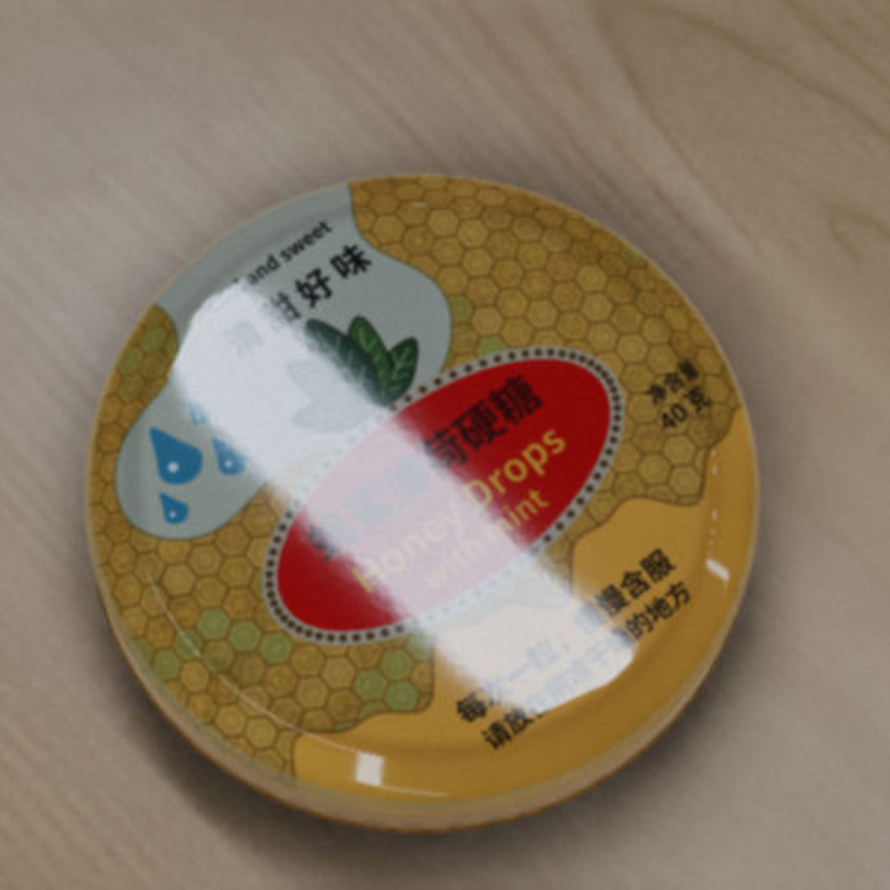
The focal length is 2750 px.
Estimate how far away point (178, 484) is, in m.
0.287
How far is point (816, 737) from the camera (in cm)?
30.3
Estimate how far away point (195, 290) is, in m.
0.295
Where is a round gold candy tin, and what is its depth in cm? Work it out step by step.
Pixel: (447, 609)
Edge pixels: (85, 503), (757, 503)
Apparent span = 757 - 85 = 672 px
Actual span ≈ 7.1 cm
Depth = focal length × actual span / apparent span = 2750 × 7.1 / 672 = 29.1 cm
